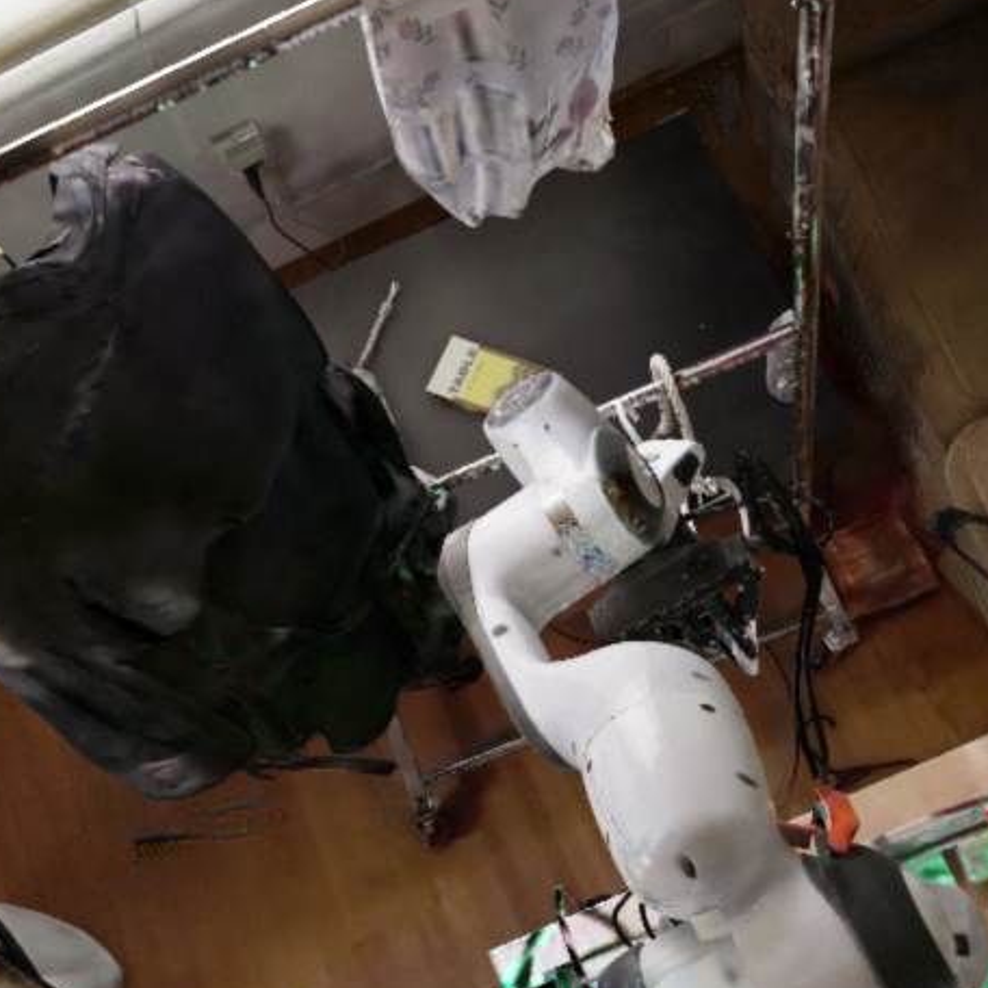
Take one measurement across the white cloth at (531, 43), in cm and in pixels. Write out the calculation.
Actual size ≈ 18.2 cm
Edges: (384, 112), (617, 4)
Size in pixels = sqrt((617 - 384)^2 + (112 - 4)^2) = 257 px
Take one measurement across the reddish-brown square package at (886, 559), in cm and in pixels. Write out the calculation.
Actual size ≈ 13.4 cm
Edges: (836, 579), (918, 548)
Size in pixels = sqrt((918 - 836)^2 + (579 - 548)^2) = 88 px
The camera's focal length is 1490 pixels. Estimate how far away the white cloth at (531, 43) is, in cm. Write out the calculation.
Distance = focal length * actual size / size in pixels = 1490 * 18.2 / 257 = 105.5 cm
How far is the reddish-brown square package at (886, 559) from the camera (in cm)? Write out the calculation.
Distance = focal length * actual size / size in pixels = 1490 * 13.4 / 88 = 226.9 cm
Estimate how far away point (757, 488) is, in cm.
208.7
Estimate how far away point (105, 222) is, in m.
1.110
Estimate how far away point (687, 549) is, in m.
1.212
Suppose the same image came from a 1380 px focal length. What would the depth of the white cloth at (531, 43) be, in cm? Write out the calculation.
Distance = focal length * actual size / size in pixels = 1380 * 18.2 / 257 = 97.7 cm
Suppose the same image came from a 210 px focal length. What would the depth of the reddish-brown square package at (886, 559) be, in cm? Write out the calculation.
Distance = focal length * actual size / size in pixels = 210 * 13.4 / 88 = 32.0 cm
